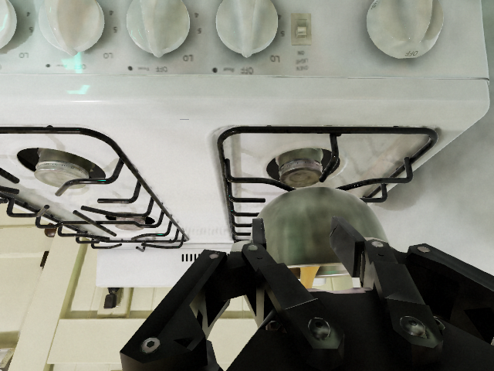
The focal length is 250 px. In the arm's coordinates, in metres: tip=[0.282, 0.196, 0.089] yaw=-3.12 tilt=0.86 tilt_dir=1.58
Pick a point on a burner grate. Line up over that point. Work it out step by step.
Burner grate: pixel (433, 134)
Spot straight below the gripper: (283, 109)
Error right in the picture: about 0.150 m
Error up in the picture: about -0.034 m
Picture right, in the arm's axes = (cos(yaw), sin(yaw)) = (cos(-3.12), sin(-3.12)) = (-1.000, -0.022)
Picture up, in the arm's axes = (-sin(yaw), cos(yaw)) = (0.022, -1.000)
Move = error right * picture right + error up * picture up = 0.150 * (-1.000, -0.022) + (-0.034) * (0.022, -1.000) = (-0.151, 0.031) m
Target = tip + move = (0.282, 0.196) + (-0.151, 0.031) = (0.131, 0.227) m
Length of the move = sqrt((-0.151)^2 + 0.031^2) = 0.154 m
Lined up before the move (within 0.02 m)? 0.154 >= 0.02, so no
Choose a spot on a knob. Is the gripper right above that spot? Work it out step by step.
Knob: pixel (245, 22)
Spot straight below the gripper: (283, 109)
Error right in the picture: about -0.031 m
Error up in the picture: about 0.054 m
Picture right, in the arm's axes = (cos(yaw), sin(yaw)) = (cos(-3.12), sin(-3.12)) = (-1.000, -0.022)
Picture up, in the arm's axes = (-sin(yaw), cos(yaw)) = (0.022, -1.000)
Move = error right * picture right + error up * picture up = -0.031 * (-1.000, -0.022) + 0.054 * (0.022, -1.000) = (0.032, -0.053) m
Target = tip + move = (0.282, 0.196) + (0.032, -0.053) = (0.314, 0.143) m
Length of the move = sqrt(0.032^2 + (-0.053)^2) = 0.062 m
Lined up (within 0.02 m)? 0.062 >= 0.02, so no
